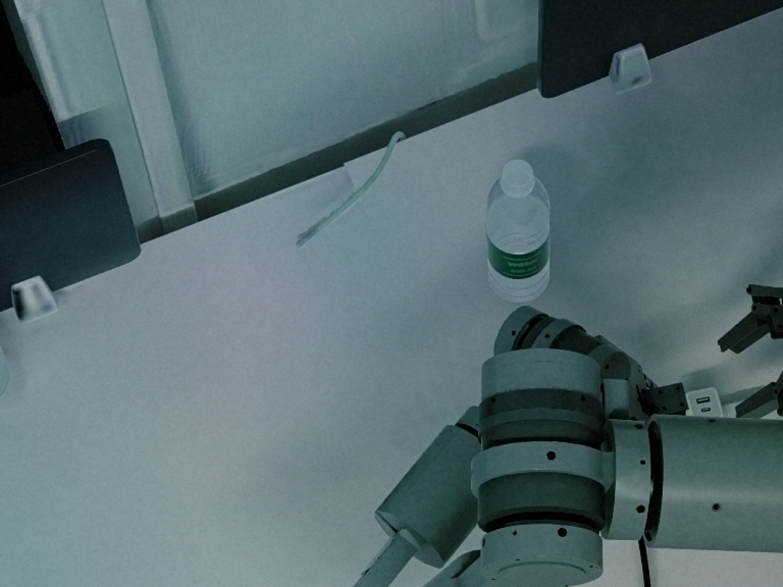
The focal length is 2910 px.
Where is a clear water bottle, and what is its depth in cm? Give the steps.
Position in the image: (513, 262)
Edges: (486, 240), (550, 238)
Size in the image = √((550 - 486)² + (240 - 238)²) = 64 px
True size ≈ 6.1 cm
Depth = focal length × true size / size in the image = 2910 × 6.1 / 64 = 277.4 cm
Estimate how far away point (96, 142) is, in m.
2.67
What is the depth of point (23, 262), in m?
2.80
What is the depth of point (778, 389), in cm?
262.2
